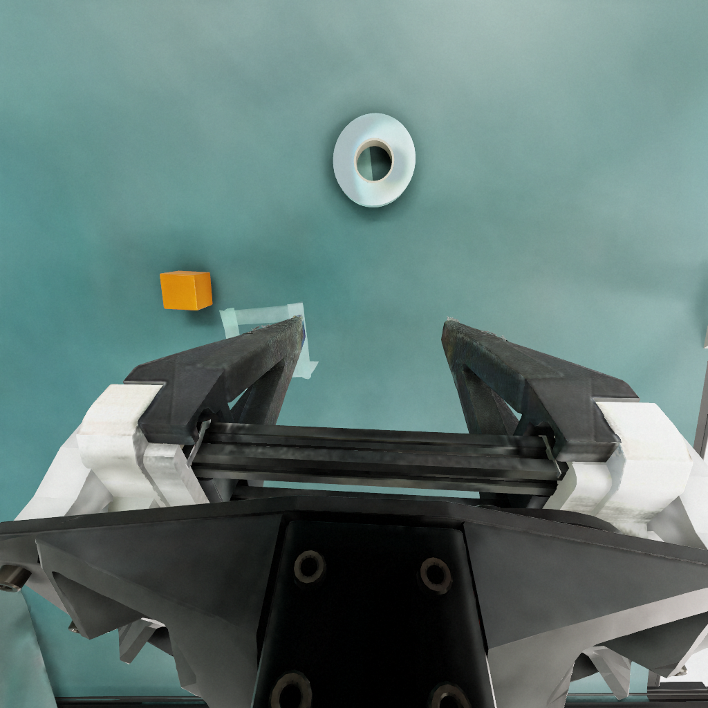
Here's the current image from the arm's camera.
- gripper tip distance to pixel (662, 55): 25 cm.
- the orange cube along-axis offset from the jaw tips: 8 cm.
- the orange cube horizontal side vs hand: Left.
- pixel (2, 520) lateral side vs the fingertips: Left.
- pixel (421, 371) L/R of the jaws: Right.
